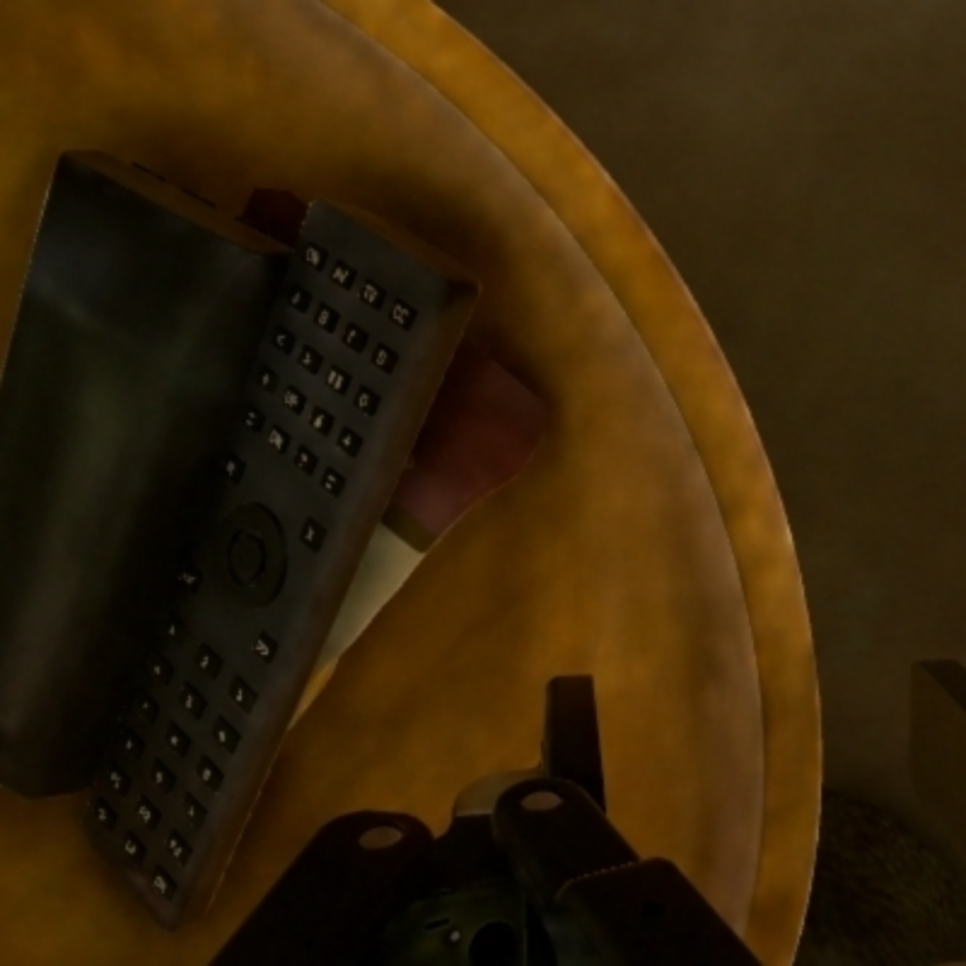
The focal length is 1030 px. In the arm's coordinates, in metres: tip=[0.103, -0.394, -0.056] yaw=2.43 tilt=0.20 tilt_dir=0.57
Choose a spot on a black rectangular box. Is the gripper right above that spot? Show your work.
Black rectangular box: at (153, 278)
Spot straight below the gripper: (739, 678)
Gap right in the image ≈ -0.116 m
Gap up in the image ≈ 0.062 m
Image right, in the arm's axes = (cos(yaw), sin(yaw)) = (cos(2.43), sin(2.43)) = (-0.757, 0.653)
Image up, in the arm's axes = (-sin(yaw), cos(yaw)) = (-0.653, -0.757)
Move = gap right × image right + gap up × image up = -0.116 × (-0.757, 0.653) + 0.062 × (-0.653, -0.757) = (0.047, -0.123) m
Goal = tip + move = (0.103, -0.394) + (0.047, -0.123) = (0.150, -0.517) m
Length of the move = √(0.047² + (-0.123)²) = 0.132 m
Lined up (within 0.02 m)? 0.132 ≥ 0.02, so no
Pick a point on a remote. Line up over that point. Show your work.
Remote: at (228, 706)
Spot straight below the gripper: (739, 678)
Gap right in the image ≈ -0.114 m
Gap up in the image ≈ -0.038 m
Image right, in the arm's axes = (cos(yaw), sin(yaw)) = (cos(2.43), sin(2.43)) = (-0.757, 0.653)
Image up, in the arm's axes = (-sin(yaw), cos(yaw)) = (-0.653, -0.757)
Move = gap right × image right + gap up × image up = -0.114 × (-0.757, 0.653) + (-0.038) × (-0.653, -0.757) = (0.111, -0.046) m
Goal = tip + move = (0.103, -0.394) + (0.111, -0.046) = (0.214, -0.440) m
Length of the move = √(0.111² + (-0.046)²) = 0.120 m
Lined up to begin with (within 0.02 m)? 0.120 ≥ 0.02, so no
